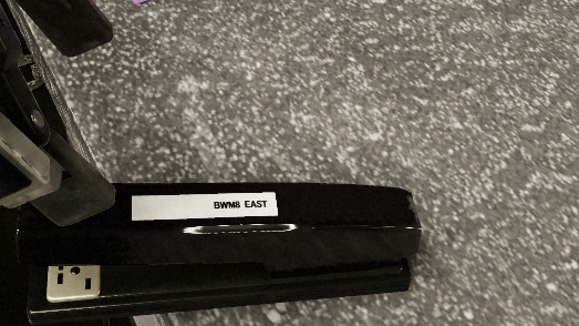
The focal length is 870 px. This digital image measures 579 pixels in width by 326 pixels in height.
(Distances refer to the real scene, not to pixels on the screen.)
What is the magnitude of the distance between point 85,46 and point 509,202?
0.222m

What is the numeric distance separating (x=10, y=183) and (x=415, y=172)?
9.99 inches

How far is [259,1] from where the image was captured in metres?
0.529

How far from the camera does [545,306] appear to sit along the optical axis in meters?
0.394

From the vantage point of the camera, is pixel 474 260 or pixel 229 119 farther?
pixel 229 119

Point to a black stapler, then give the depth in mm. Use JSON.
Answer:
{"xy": [114, 268], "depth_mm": 385}

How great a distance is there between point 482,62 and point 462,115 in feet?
0.159

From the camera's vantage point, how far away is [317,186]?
376mm

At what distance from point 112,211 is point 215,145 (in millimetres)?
106

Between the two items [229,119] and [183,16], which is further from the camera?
[183,16]

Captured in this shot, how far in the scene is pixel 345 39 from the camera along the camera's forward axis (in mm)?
510

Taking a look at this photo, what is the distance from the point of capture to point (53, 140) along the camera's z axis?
0.262m

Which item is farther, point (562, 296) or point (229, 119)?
point (229, 119)

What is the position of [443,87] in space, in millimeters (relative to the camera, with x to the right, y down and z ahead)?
(88, -43, 488)

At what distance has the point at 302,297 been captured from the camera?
1.273 feet

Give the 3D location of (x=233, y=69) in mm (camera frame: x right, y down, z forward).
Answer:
(-31, -52, 488)

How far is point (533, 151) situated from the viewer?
0.459 meters

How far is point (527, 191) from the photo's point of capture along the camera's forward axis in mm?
440
